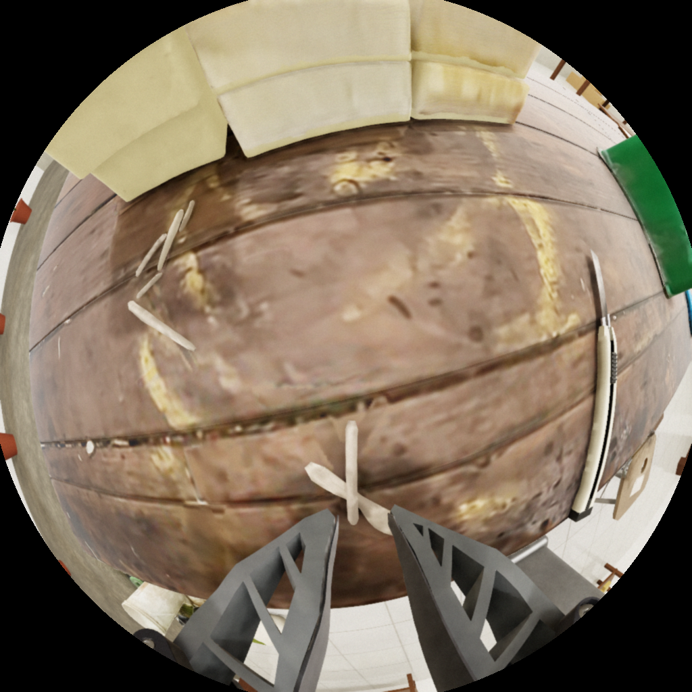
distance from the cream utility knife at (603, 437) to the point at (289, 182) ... 243 mm
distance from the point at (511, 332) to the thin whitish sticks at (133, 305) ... 201 mm
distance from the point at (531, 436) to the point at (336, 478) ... 102 mm
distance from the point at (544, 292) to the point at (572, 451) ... 99 mm
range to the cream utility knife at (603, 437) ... 87 mm
